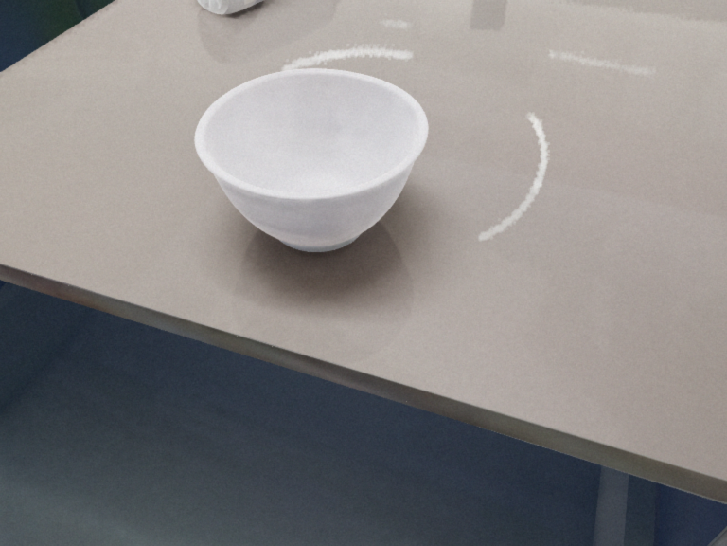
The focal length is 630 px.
How do the spot at pixel (265, 39) and the white bowl at (332, 154) compare, which is closer to the camera? the white bowl at (332, 154)
How do the spot at pixel (726, 300) and the spot at pixel (715, 441) compare, which is closer to the camera? the spot at pixel (715, 441)
How do the spot at pixel (240, 168) and the spot at pixel (222, 536) compare, which is closer to the camera? the spot at pixel (240, 168)
How do the spot at pixel (193, 191) and the spot at pixel (301, 196) compare, which is closer to the camera? the spot at pixel (301, 196)
